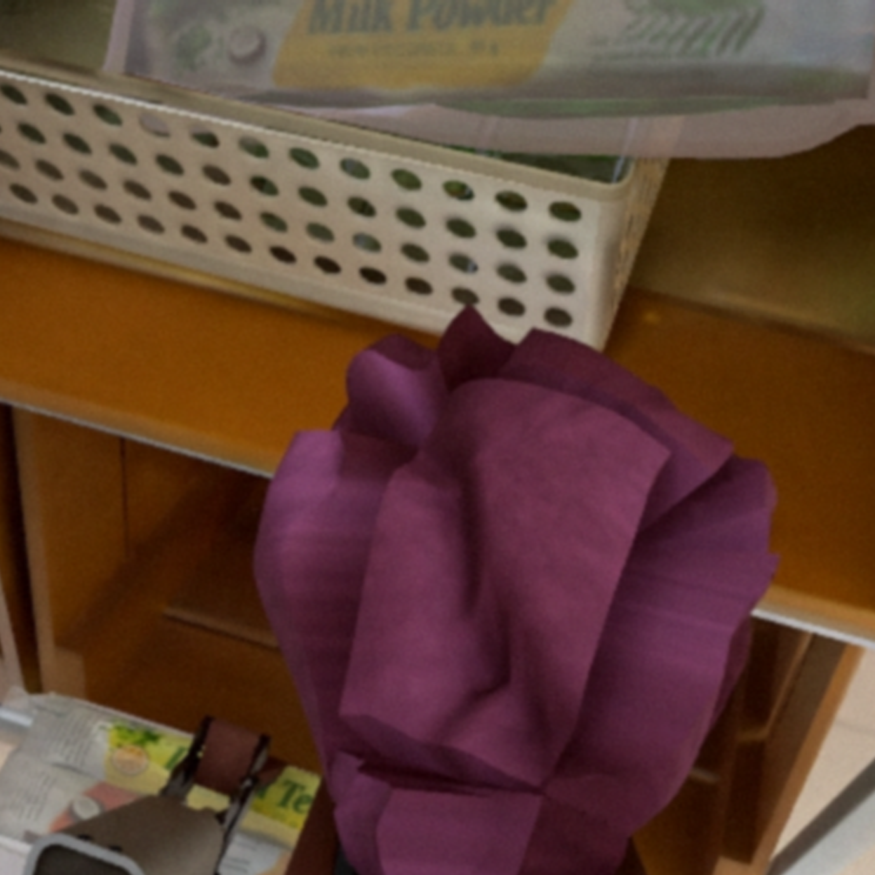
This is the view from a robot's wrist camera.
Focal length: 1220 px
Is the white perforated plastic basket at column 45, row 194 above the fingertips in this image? Yes.
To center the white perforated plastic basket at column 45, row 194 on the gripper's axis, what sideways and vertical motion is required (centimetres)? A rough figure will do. The gripper should go 15 cm left and 11 cm up.
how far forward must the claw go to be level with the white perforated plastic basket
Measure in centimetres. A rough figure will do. 26 cm.
